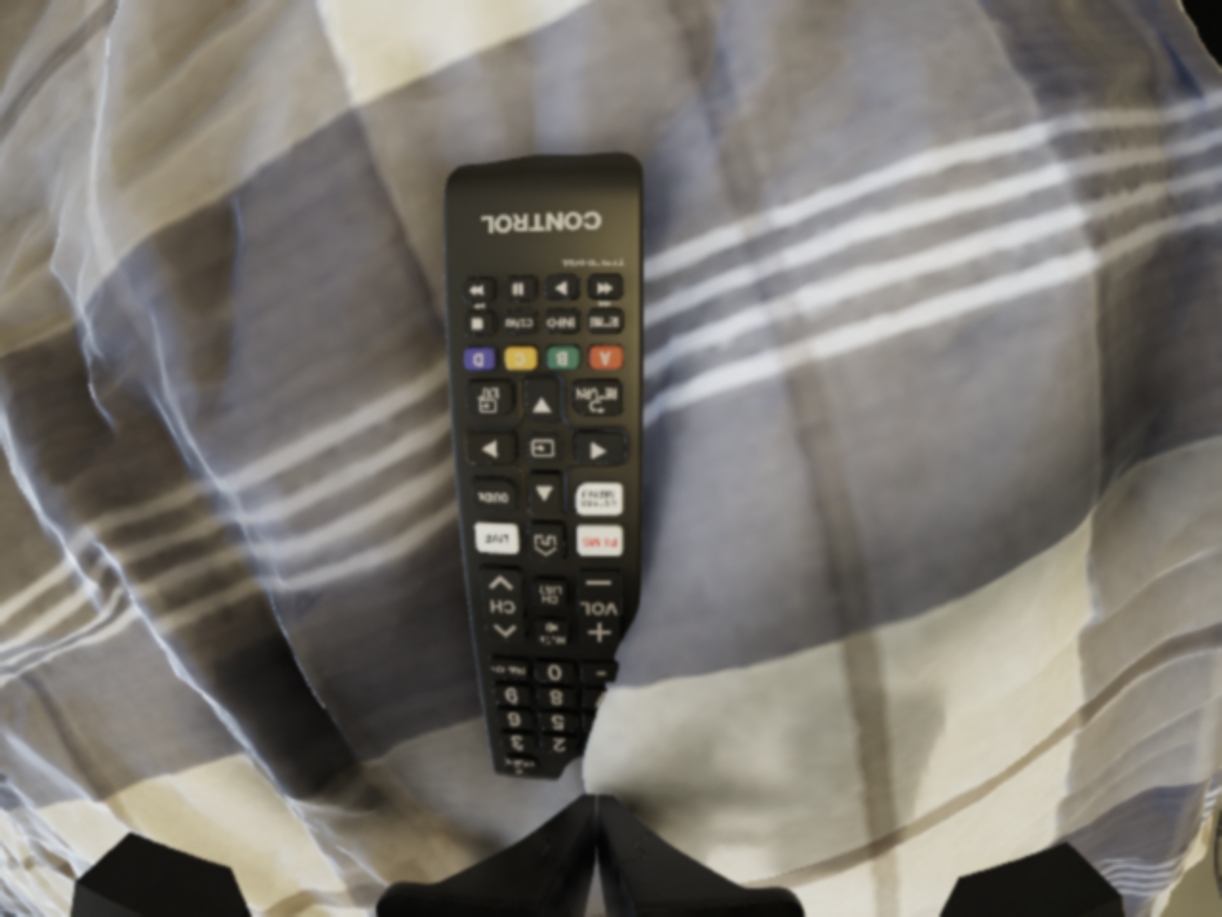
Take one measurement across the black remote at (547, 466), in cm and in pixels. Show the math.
Physical span ~ 4.2 cm
Edges: (454, 466), (643, 466)
Apparent span = 643 - 454 = 189 px
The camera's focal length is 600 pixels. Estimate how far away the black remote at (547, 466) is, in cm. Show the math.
Depth = focal length * physical span / apparent span = 600 * 4.2 / 189 = 13.3 cm
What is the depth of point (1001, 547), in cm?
11.5
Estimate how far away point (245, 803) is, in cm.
17.3
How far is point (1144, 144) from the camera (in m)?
0.102
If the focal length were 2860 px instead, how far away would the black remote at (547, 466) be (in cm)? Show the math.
Depth = focal length * physical span / apparent span = 2860 * 4.2 / 189 = 63.6 cm
